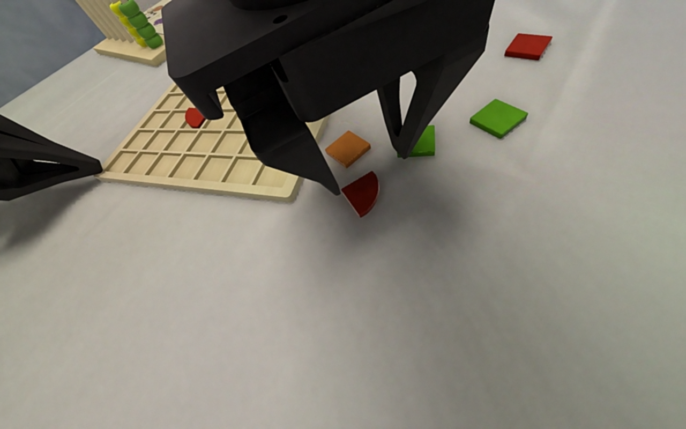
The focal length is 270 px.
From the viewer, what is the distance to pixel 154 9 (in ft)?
1.673

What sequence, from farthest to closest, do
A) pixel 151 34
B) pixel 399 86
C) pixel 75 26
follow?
pixel 75 26 > pixel 151 34 > pixel 399 86

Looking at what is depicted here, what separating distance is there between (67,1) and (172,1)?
652mm

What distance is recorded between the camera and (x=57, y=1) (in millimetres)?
475

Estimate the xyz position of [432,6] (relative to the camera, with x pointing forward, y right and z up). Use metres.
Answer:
(0.080, 0.026, 0.061)

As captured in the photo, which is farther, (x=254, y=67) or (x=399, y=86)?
(x=399, y=86)

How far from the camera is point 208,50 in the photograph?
0.068 m

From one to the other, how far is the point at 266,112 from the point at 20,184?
293 millimetres

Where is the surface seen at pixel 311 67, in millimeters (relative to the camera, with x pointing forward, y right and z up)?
(74, -9, 40)

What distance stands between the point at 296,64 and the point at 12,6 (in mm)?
718

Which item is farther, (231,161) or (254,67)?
(231,161)

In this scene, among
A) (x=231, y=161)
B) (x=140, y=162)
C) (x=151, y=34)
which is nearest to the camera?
(x=231, y=161)

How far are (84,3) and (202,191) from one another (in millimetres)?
455

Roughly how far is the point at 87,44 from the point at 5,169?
18.30 inches

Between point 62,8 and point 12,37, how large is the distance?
94 millimetres

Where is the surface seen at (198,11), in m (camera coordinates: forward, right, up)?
(0.086, -0.046, 0.065)

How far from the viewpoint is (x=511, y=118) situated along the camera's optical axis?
0.176m

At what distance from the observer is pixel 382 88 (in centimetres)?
14.3

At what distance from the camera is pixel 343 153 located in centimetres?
19.7

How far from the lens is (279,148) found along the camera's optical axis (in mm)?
88

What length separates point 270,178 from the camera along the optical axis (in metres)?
0.204

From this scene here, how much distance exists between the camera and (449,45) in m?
0.087

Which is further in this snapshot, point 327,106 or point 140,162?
point 140,162
